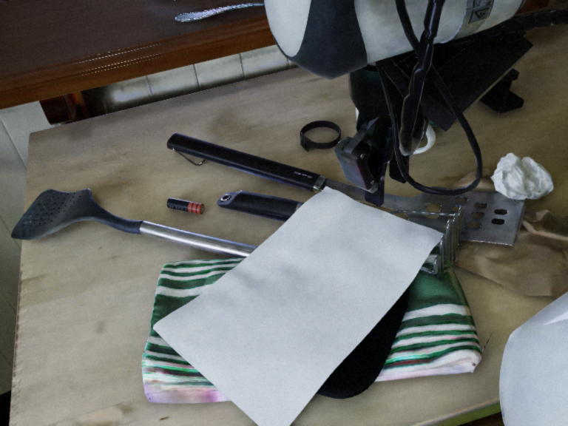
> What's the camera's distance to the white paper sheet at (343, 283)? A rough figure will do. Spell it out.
sixty-four centimetres
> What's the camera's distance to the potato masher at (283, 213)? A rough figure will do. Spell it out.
seventy-four centimetres
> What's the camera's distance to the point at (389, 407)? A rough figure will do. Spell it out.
fifty-seven centimetres
